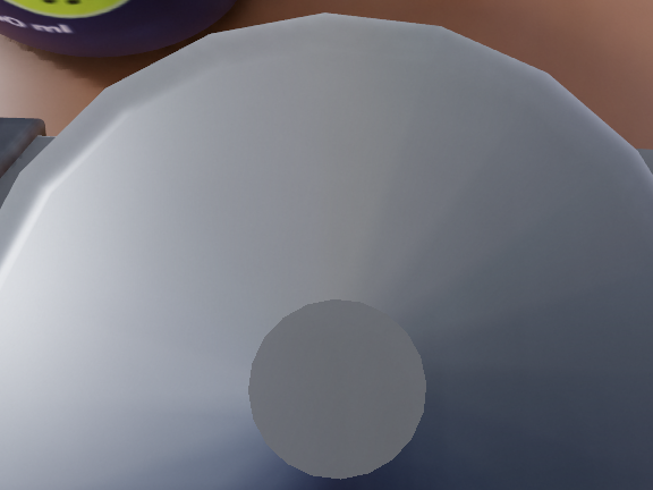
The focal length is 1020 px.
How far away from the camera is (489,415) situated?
23 millimetres

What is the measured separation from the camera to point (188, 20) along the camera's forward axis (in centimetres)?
24.8

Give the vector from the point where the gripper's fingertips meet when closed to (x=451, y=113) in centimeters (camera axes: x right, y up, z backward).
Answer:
(0.1, 0.6, 5.1)

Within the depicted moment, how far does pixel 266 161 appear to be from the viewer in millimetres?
24

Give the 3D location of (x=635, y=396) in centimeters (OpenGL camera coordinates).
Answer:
(0.7, -0.3, -2.3)

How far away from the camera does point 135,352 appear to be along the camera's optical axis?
0.023 m

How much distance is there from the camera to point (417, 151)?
0.024 m

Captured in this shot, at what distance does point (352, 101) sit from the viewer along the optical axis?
0.079 ft

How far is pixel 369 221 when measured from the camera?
2.4 cm

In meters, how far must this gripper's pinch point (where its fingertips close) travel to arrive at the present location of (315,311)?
0.052

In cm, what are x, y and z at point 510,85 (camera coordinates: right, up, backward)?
(0.4, 0.4, -2.4)

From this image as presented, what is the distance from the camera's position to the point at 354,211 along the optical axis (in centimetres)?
2.4

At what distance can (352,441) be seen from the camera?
0.023m

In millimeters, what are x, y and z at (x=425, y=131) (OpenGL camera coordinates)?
(2, 3, -24)
